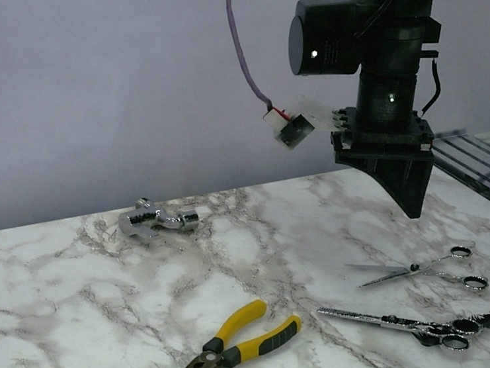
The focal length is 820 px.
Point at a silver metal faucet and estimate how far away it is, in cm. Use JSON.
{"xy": [137, 217], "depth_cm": 93.8}
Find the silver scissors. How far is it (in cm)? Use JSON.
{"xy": [399, 322], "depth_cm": 77.1}
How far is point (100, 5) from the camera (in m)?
0.938
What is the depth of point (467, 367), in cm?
72.4
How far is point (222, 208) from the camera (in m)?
1.010
